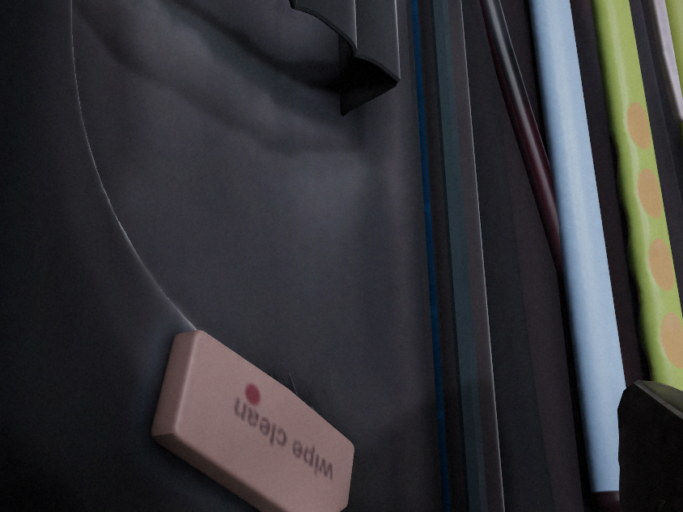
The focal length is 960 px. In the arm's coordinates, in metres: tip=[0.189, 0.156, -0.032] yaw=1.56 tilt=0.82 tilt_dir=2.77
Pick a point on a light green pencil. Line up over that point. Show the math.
Light green pencil: at (643, 226)
Going straight down, the gripper lands at: (295, 434)
Offset right in the image ≈ 0.070 m
Offset up in the image ≈ 0.041 m
Image right, in the arm's axes = (cos(yaw), sin(yaw)) = (cos(1.56), sin(1.56)) = (0.011, 1.000)
Image up, in the arm's axes = (-sin(yaw), cos(yaw)) = (-1.000, 0.011)
Move = offset right * image right + offset up * image up = 0.070 * (0.011, 1.000) + 0.041 * (-1.000, 0.011) = (-0.040, 0.070) m
Target = tip + move = (0.189, 0.156) + (-0.040, 0.070) = (0.149, 0.226) m
Distance to move = sqrt((-0.040)^2 + 0.070^2) = 0.081 m
Lined up to begin with (within 0.02 m)? 0.081 >= 0.02, so no
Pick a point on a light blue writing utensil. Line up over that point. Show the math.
Light blue writing utensil: at (566, 95)
Going straight down, the gripper lands at: (295, 434)
Offset right in the image ≈ 0.056 m
Offset up in the image ≈ 0.064 m
Image right, in the arm's axes = (cos(yaw), sin(yaw)) = (cos(1.56), sin(1.56)) = (0.011, 1.000)
Image up, in the arm's axes = (-sin(yaw), cos(yaw)) = (-1.000, 0.011)
Move = offset right * image right + offset up * image up = 0.056 * (0.011, 1.000) + 0.064 * (-1.000, 0.011) = (-0.063, 0.057) m
Target = tip + move = (0.189, 0.156) + (-0.063, 0.057) = (0.126, 0.213) m
Distance to move = sqrt((-0.063)^2 + 0.057^2) = 0.085 m
Lined up to begin with (within 0.02 m)? 0.085 >= 0.02, so no
